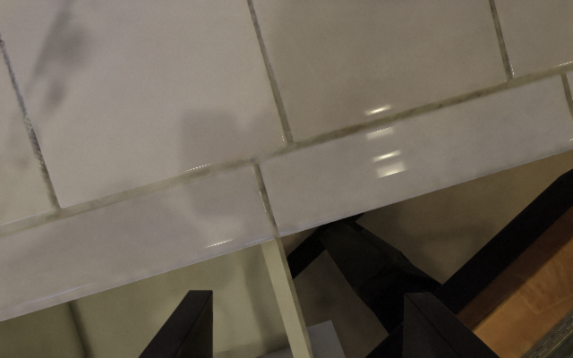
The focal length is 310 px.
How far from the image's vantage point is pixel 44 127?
14.0 centimetres

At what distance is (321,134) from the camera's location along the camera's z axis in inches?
5.79

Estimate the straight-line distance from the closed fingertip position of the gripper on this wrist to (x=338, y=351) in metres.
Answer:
0.258

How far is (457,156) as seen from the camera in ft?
0.490

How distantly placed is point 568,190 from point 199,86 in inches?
16.20

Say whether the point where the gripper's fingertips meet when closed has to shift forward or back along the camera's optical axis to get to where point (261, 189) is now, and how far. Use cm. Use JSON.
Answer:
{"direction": "forward", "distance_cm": 5.7}

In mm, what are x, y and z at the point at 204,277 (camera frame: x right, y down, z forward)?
(-87, 104, 329)

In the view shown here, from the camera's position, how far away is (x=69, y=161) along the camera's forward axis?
142 mm

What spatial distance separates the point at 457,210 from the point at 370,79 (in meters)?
1.118

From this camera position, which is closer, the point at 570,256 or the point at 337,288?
the point at 570,256

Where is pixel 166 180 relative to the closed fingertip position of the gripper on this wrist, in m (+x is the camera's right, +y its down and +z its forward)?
(-0.062, -0.041, 0.055)

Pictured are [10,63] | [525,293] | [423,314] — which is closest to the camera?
[423,314]

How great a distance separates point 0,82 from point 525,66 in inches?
9.62

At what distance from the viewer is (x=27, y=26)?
0.453 feet

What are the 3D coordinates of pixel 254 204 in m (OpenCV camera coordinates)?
(-0.015, 0.012, 0.146)

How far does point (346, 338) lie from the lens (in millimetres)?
1100

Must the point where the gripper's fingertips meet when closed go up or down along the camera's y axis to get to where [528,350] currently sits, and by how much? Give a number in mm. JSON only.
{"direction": "down", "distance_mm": 118}

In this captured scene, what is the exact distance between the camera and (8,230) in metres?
0.142

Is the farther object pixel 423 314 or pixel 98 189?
pixel 98 189

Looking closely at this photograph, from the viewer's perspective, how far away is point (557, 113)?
151 millimetres

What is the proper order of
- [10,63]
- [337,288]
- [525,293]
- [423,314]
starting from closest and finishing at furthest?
[423,314], [10,63], [525,293], [337,288]

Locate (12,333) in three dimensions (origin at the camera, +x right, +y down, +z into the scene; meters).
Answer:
(-0.227, 0.128, 0.256)

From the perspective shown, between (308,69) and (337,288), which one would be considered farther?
(337,288)

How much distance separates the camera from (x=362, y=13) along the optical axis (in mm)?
145

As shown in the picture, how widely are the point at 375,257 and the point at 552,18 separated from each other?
536mm

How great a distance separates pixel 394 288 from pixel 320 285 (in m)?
0.613

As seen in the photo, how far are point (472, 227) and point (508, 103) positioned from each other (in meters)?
1.123
